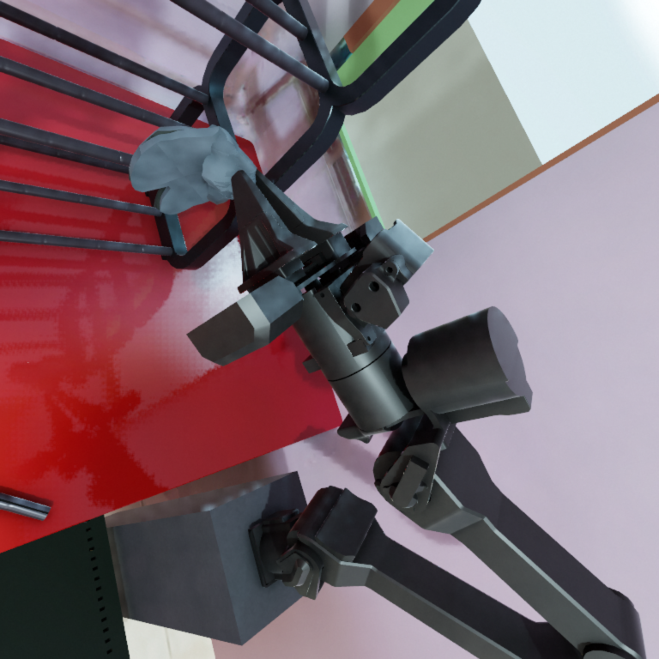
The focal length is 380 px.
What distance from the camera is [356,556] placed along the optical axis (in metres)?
0.367

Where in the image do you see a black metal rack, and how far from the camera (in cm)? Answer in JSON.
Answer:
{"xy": [250, 17], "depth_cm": 39.2}

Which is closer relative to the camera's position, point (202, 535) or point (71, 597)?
point (202, 535)

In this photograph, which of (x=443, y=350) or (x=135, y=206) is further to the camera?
(x=135, y=206)

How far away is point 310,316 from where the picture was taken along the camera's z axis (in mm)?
259

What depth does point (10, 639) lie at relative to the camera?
489mm

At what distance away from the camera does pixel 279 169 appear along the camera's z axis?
0.371 m

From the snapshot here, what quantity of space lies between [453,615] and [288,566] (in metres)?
0.159

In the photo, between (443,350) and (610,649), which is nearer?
(443,350)

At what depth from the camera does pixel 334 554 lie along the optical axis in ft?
1.186

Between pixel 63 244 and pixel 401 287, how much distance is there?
0.381 m

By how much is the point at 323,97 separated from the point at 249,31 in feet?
0.280

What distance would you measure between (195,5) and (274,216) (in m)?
0.132

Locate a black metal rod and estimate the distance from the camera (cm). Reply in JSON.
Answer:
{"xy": [7, 500], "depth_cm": 31.5}

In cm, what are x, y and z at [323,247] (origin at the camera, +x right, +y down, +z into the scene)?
(-0.5, -6.0, 28.2)

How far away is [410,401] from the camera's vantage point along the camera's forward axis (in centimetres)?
27.6

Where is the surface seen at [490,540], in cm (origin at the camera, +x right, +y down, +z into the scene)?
(11.7, 15.3, 27.9)

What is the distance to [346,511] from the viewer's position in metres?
0.394

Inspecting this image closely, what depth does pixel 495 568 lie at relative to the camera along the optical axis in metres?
0.288
